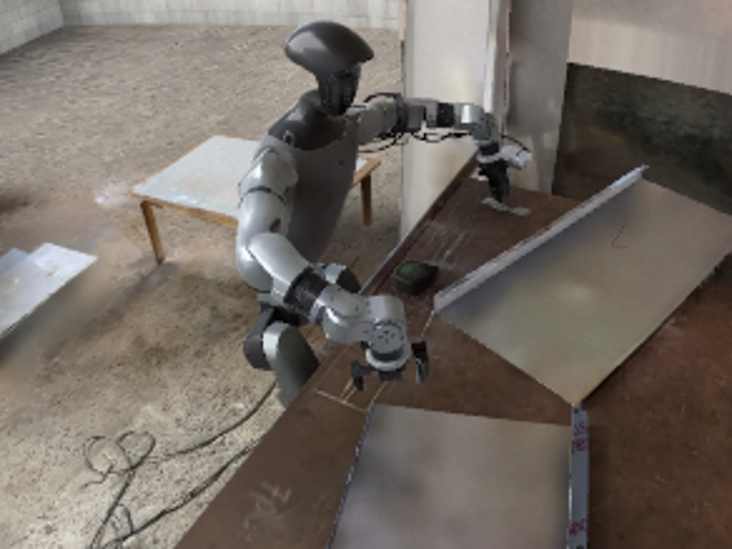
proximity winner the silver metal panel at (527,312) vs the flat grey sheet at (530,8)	The silver metal panel.
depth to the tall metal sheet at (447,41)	2.11 meters.
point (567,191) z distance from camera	2.29 meters.
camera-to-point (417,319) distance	1.19 meters.
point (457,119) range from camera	1.32 meters.
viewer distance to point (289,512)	0.86 meters.
